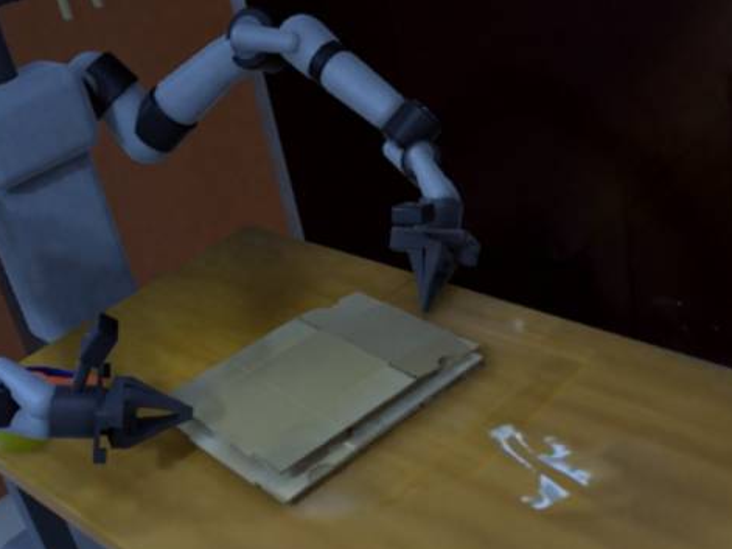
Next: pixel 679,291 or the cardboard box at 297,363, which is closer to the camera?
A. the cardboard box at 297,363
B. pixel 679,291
A
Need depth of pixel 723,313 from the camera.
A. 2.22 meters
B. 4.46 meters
A
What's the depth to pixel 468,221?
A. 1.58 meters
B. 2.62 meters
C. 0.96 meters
B
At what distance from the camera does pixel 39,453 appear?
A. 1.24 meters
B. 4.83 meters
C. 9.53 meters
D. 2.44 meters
A
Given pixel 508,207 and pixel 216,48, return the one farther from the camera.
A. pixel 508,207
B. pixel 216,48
A
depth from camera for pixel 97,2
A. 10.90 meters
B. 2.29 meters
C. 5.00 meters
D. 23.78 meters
B
